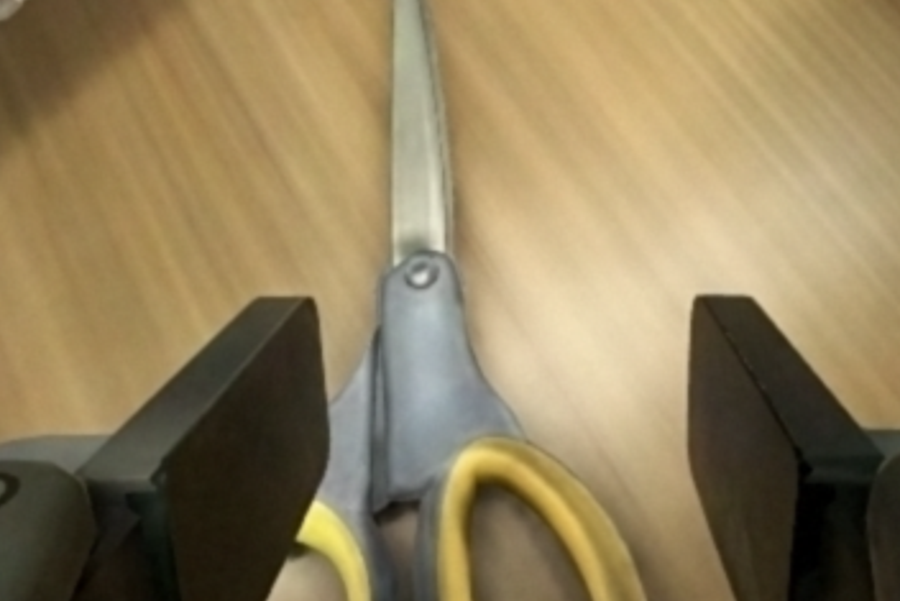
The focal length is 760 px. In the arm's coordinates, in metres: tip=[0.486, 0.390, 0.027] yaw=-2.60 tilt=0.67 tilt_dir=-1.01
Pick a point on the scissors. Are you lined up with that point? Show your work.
Scissors: at (407, 387)
Spot straight below the gripper: (522, 445)
Offset right in the image ≈ -0.024 m
Offset up in the image ≈ 0.013 m
Image right, in the arm's axes = (cos(yaw), sin(yaw)) = (cos(-2.60), sin(-2.60)) = (-0.857, -0.516)
Image up, in the arm's axes = (-sin(yaw), cos(yaw)) = (0.516, -0.857)
Move = offset right × image right + offset up × image up = -0.024 × (-0.857, -0.516) + 0.013 × (0.516, -0.857) = (0.027, 0.001) m
Goal = tip + move = (0.486, 0.390) + (0.027, 0.001) = (0.513, 0.391) m
Distance to move = √(0.027² + 0.001²) = 0.027 m
Lined up (within 0.02 m)? 0.027 ≥ 0.02, so no
